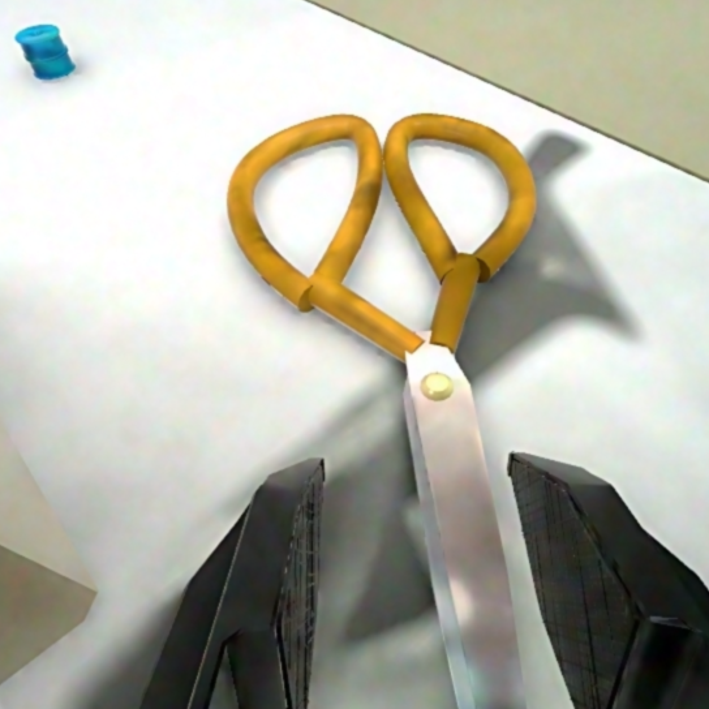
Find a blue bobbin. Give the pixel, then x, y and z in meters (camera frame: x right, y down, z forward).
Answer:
(50, 65), at (-0.149, -0.140, 0.273)

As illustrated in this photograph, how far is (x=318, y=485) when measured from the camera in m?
0.10

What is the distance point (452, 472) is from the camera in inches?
4.74

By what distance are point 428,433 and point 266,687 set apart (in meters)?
0.08

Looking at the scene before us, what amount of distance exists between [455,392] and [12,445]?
0.12m

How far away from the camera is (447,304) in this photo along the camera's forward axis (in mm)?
153

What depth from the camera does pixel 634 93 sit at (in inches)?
9.69

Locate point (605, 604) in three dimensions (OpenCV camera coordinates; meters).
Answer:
(0.032, 0.032, 0.061)

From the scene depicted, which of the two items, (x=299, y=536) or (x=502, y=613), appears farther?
(x=502, y=613)

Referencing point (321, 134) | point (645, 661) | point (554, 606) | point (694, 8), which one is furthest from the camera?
point (694, 8)

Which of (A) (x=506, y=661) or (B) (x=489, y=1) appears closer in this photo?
(A) (x=506, y=661)

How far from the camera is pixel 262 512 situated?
7.2 cm

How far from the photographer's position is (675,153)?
215 mm

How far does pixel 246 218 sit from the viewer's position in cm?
18.3

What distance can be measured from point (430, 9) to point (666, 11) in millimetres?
130

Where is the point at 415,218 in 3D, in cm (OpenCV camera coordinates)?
(2.1, -4.5, 18.1)

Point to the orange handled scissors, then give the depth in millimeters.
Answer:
(468, 597), 102 millimeters

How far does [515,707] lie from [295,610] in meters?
0.06

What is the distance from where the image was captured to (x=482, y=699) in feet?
0.30
